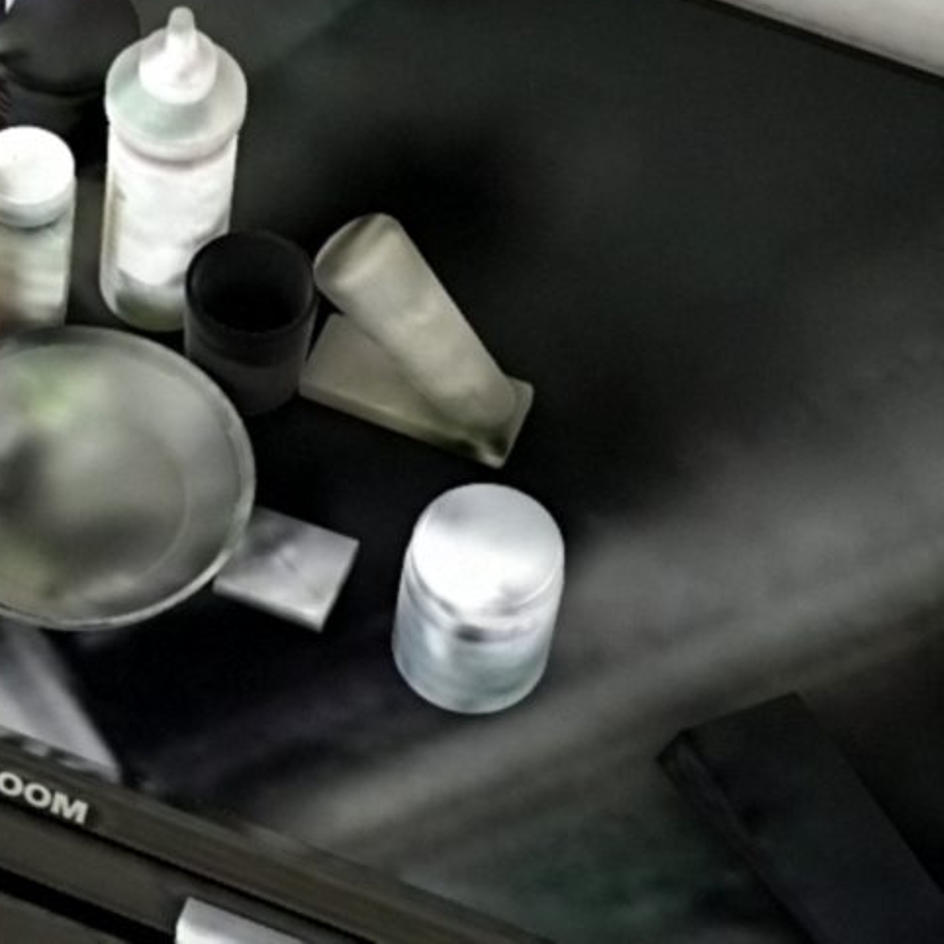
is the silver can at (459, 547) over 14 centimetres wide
No.
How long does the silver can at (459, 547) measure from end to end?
9 centimetres.
